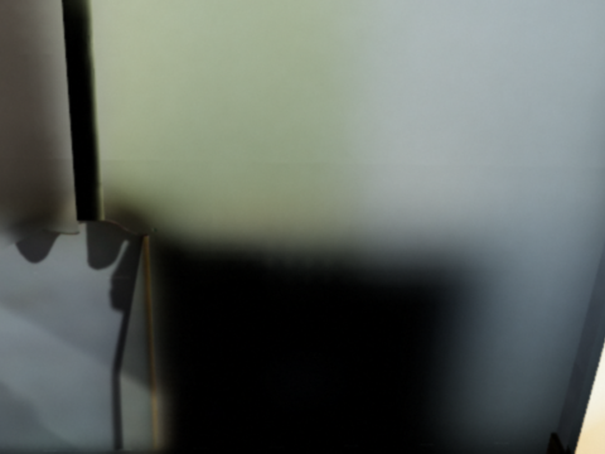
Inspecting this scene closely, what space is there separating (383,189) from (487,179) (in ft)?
1.01

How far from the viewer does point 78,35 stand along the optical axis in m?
2.23

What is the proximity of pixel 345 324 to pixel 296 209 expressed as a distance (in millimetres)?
445

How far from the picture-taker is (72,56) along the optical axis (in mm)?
2253

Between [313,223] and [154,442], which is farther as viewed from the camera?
[154,442]

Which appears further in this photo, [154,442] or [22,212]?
[154,442]

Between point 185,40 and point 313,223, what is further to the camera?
point 313,223

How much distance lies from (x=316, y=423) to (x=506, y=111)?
1217mm

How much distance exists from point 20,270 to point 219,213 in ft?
2.03

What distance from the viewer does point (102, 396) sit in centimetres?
278.2

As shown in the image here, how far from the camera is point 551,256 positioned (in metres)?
2.70

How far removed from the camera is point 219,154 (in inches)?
95.66

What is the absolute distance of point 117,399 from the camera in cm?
279.3

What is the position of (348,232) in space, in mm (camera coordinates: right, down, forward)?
(138, 17, 2587)

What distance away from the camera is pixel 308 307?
2.70 metres

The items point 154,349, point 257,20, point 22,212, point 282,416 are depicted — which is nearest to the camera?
point 257,20

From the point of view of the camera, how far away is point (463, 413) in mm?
2959

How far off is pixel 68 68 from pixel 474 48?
3.594 feet

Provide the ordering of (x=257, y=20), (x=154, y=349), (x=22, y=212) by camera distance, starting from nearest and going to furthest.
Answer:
1. (x=257, y=20)
2. (x=22, y=212)
3. (x=154, y=349)

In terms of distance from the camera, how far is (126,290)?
2.61 m

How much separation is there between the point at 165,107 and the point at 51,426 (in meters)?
1.18

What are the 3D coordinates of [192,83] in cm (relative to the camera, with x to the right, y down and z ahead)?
(-29.9, -38.8, 232.6)

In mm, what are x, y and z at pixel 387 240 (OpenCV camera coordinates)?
(258, 40, 2612)
